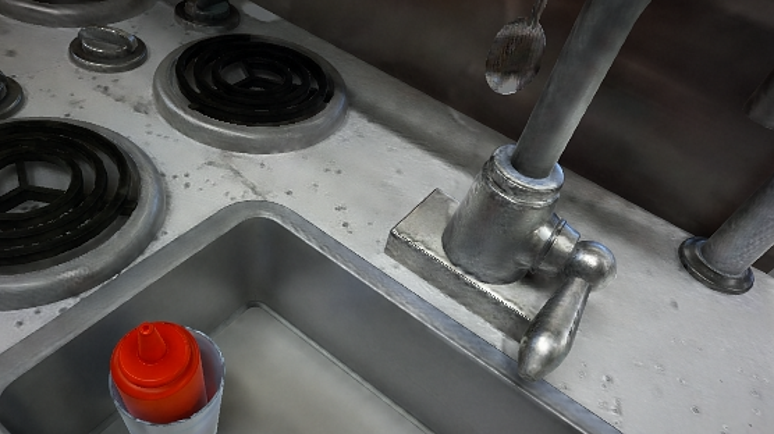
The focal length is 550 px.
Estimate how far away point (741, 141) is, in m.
0.309
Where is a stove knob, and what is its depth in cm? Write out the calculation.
Location: (103, 42)
Edges: (79, 41), (136, 41)
Apparent size = 136 - 79 = 57 px
Real size: about 3.8 cm
Depth = focal length * real size / apparent size = 550 * 3.8 / 57 = 36.7 cm
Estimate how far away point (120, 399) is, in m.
0.242
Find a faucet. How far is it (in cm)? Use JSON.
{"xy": [610, 21], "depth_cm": 18.9}
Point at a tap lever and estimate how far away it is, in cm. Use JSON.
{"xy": [538, 355], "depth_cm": 23.3}
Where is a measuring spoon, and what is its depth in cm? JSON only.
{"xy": [510, 47], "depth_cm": 30.8}
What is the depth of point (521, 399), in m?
0.257
